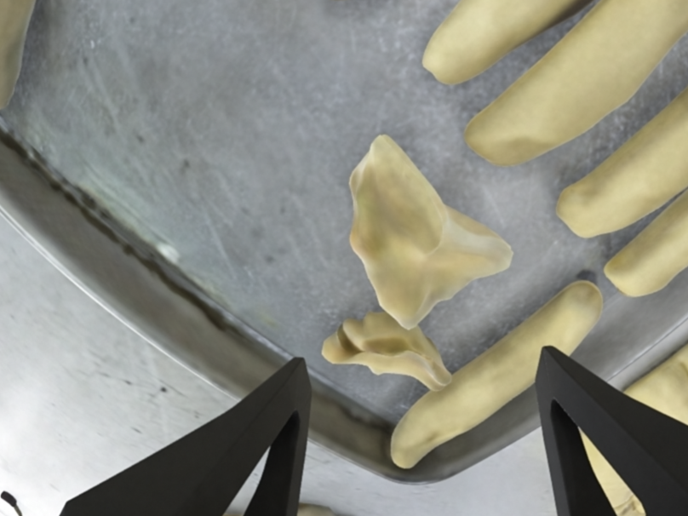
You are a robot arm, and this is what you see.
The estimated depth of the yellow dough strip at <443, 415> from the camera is 8.0 inches.
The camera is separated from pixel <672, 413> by 8.1 inches.
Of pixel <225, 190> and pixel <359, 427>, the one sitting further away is pixel <359, 427>.
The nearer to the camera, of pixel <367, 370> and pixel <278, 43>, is pixel <278, 43>.
